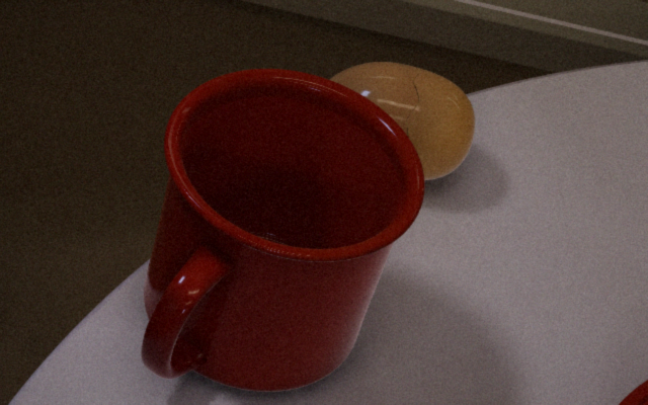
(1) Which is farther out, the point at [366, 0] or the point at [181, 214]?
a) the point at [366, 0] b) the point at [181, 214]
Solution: a
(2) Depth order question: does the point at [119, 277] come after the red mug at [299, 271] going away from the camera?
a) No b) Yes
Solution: b
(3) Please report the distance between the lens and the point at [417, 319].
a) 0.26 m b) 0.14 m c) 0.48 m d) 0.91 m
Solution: d
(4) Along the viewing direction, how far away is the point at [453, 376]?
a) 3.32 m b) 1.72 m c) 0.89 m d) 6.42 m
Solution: c
